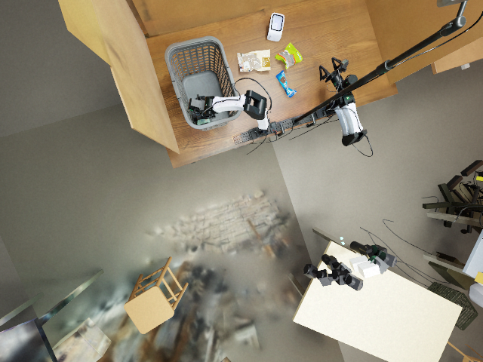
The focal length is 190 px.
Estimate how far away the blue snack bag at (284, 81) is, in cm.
131.5
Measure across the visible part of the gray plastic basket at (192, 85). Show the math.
True size ~ 30.8 cm
Edge pixels: (175, 91), (232, 73)
Size in the image = sqrt((232 - 175)**2 + (91 - 73)**2) = 60 px
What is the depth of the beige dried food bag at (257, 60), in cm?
130.5
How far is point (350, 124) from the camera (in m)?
1.148
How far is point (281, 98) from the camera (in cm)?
130.1
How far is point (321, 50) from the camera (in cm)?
133.1
